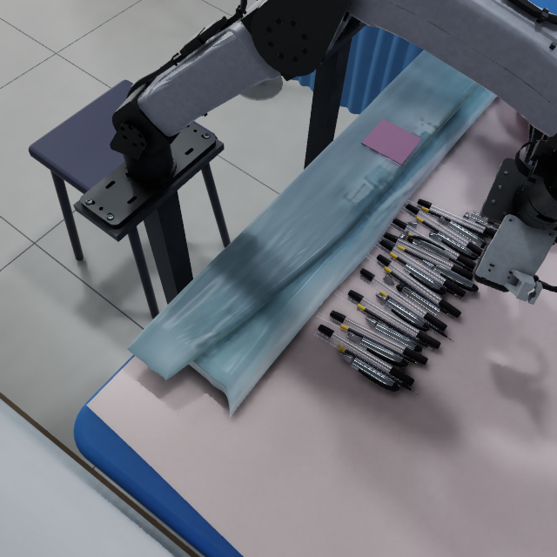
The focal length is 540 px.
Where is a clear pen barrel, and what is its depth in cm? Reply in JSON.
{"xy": [392, 267], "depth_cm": 68.2}
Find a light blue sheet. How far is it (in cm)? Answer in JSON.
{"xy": [271, 296], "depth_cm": 62.1}
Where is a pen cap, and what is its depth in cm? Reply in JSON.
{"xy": [473, 237], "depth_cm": 70.8}
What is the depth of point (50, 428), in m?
1.295
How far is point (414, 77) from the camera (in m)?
0.820
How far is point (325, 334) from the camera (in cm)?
63.5
